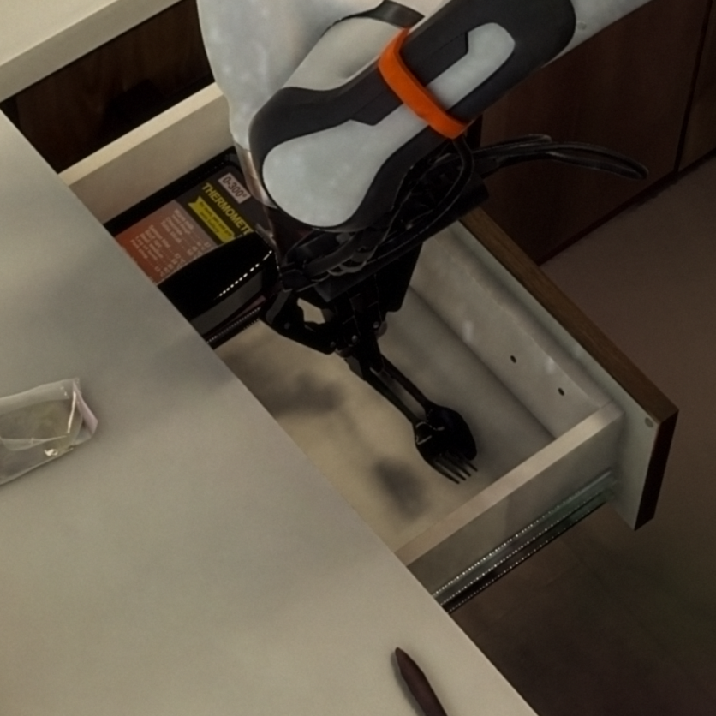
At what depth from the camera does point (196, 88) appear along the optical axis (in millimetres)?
1910

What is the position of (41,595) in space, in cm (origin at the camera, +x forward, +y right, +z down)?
(154.7, -19.6, 14.7)

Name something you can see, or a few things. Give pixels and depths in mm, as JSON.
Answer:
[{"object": "black plastic fork", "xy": [435, 442], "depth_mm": 1751}]

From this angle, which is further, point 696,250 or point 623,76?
point 696,250

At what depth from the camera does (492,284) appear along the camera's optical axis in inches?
69.11

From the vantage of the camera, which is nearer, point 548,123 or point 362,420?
point 362,420

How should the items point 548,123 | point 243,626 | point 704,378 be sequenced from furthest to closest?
point 704,378, point 548,123, point 243,626

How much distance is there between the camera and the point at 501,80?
54.71 inches

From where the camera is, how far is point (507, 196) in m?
2.467

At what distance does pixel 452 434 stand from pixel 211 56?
0.360 meters

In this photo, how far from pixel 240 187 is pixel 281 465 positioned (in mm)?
355

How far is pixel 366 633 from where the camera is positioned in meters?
1.536

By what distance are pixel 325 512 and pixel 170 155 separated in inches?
15.37

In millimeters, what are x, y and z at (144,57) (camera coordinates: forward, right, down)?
(1891, -163, -228)

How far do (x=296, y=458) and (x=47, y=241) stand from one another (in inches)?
9.45

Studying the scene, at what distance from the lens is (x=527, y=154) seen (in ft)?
5.207

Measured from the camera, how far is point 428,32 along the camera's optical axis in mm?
1391

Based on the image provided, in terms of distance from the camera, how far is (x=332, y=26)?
1538 millimetres
